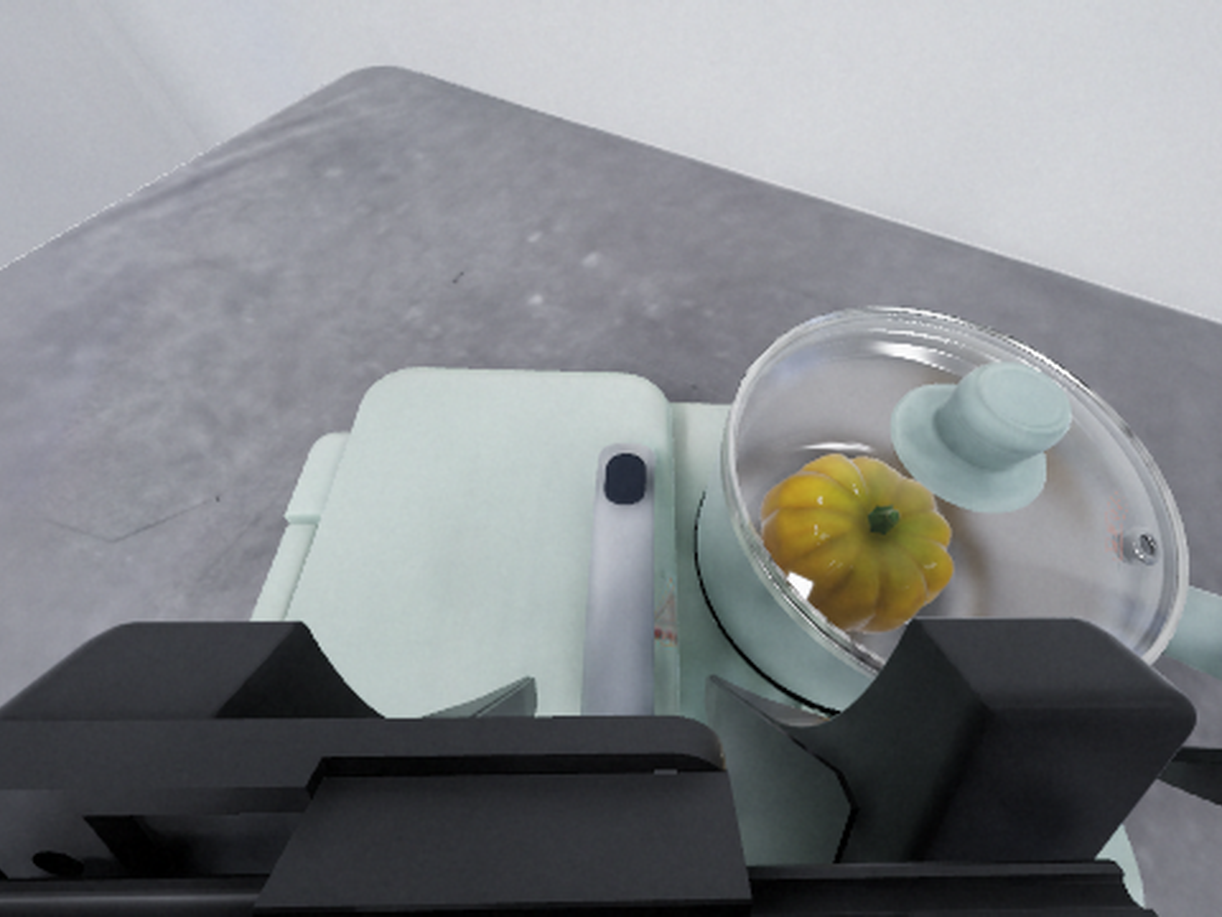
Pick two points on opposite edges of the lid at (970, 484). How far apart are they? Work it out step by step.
Real size ≈ 15.7 cm
Opposite edges: (730, 487), (1165, 483)
Apparent size = √((1165 - 730)² + (487 - 483)²) = 435 px
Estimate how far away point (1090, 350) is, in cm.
40.3
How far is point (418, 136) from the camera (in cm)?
53.1
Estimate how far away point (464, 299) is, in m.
0.412
